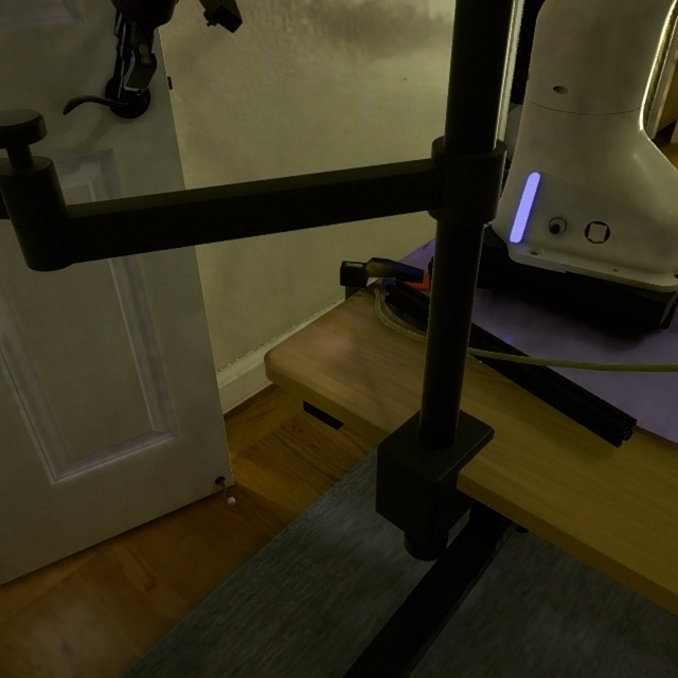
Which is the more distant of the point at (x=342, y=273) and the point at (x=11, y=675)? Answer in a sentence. I think the point at (x=11, y=675).
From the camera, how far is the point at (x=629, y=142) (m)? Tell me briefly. 0.581 meters, roughly.
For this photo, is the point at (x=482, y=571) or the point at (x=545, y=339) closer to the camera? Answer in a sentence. The point at (x=545, y=339) is closer to the camera.
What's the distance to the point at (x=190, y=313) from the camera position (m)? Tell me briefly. Looks like 1.169 meters.
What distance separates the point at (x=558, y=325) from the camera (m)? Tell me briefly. Estimated at 0.617 meters.
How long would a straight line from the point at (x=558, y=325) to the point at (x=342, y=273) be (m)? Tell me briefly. approx 0.229 meters
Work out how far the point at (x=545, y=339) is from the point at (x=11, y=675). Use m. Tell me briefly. Estimated: 1.143 meters.
